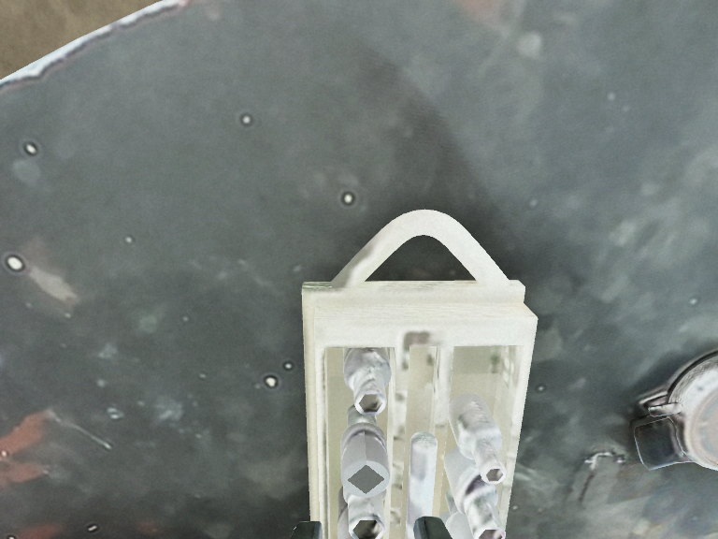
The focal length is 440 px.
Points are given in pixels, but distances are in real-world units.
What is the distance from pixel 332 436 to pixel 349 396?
15mm

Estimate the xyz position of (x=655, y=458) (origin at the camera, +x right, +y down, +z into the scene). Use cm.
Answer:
(10.1, 6.4, 15.1)

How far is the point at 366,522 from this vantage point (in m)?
0.12

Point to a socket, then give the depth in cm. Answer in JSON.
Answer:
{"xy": [361, 447], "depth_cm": 10.8}

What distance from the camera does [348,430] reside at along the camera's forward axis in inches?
4.55

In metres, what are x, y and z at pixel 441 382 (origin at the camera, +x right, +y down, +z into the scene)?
(0.021, 0.029, 0.112)

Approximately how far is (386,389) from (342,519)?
3.9 centimetres

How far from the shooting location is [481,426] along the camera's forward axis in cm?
11.6

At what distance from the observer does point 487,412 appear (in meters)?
0.12

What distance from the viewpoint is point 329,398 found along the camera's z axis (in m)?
0.13

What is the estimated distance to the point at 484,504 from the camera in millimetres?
116

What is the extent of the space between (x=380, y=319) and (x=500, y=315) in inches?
1.17

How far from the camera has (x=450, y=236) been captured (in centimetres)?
10.9

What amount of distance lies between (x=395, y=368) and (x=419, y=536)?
3.7 cm

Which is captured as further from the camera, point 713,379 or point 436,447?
point 713,379

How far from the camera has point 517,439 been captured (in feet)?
0.39

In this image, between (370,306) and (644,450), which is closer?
(370,306)

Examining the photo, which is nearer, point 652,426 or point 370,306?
point 370,306
